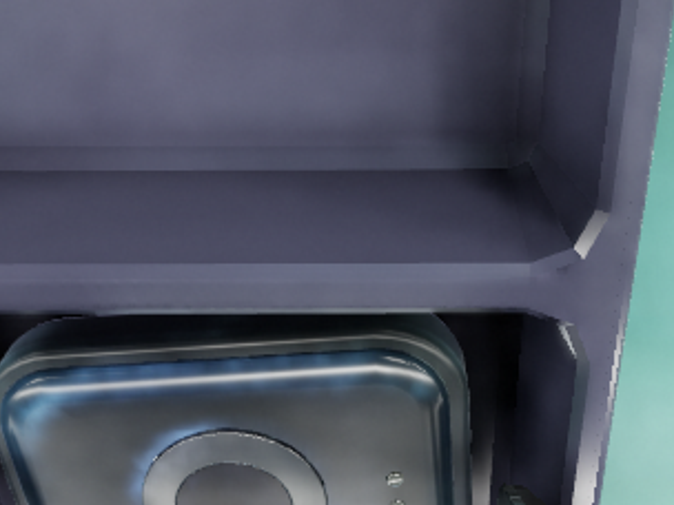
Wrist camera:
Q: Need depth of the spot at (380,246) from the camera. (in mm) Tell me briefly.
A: About 74 mm.
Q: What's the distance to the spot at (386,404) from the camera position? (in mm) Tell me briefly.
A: Its depth is about 86 mm.
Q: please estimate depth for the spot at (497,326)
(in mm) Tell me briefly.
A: Its depth is about 95 mm.
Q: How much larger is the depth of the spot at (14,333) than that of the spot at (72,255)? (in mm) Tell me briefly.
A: It's 24 mm farther away.
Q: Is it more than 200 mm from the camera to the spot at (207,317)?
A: no
